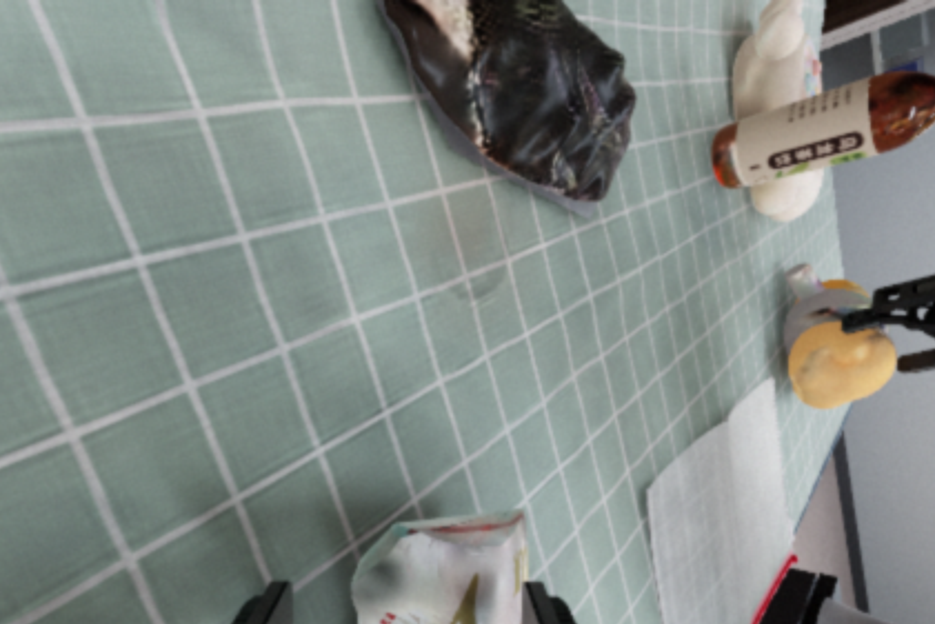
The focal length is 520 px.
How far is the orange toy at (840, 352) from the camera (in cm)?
63.5
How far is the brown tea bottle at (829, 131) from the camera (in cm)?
45.5
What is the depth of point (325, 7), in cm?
23.2
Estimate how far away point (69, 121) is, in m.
0.17
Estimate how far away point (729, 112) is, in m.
0.57
